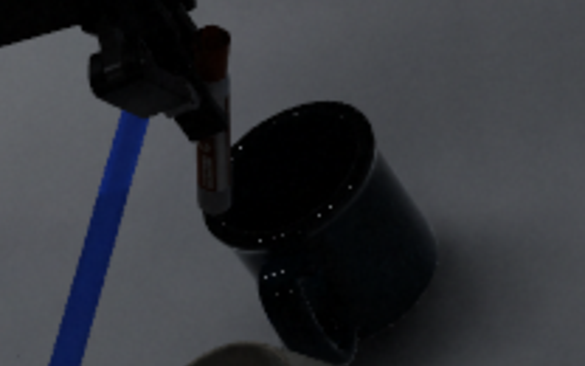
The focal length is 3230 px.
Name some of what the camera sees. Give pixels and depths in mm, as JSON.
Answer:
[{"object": "dark mug", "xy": [344, 240], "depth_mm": 1715}]

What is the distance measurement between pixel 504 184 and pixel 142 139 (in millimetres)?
290

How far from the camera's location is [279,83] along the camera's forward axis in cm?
196.1

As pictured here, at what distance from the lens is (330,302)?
5.703ft

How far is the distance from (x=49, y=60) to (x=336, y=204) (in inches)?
17.70

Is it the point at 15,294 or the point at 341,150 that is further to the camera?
the point at 15,294

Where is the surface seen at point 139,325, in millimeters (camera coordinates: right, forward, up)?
(-88, 1866, -82)

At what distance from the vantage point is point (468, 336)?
1722 mm

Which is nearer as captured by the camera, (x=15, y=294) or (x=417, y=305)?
(x=417, y=305)

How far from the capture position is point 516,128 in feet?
5.976

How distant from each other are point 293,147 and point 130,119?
249 mm

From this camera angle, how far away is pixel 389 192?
1734 millimetres

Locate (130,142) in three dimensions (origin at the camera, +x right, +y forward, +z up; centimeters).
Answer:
(-10.0, 199.4, 2.5)

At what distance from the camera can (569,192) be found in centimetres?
176.1

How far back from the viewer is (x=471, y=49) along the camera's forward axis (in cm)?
189.1

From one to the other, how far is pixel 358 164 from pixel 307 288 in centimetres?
7.4

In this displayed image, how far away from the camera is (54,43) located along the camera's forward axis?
6.928ft

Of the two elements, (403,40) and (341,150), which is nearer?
(341,150)
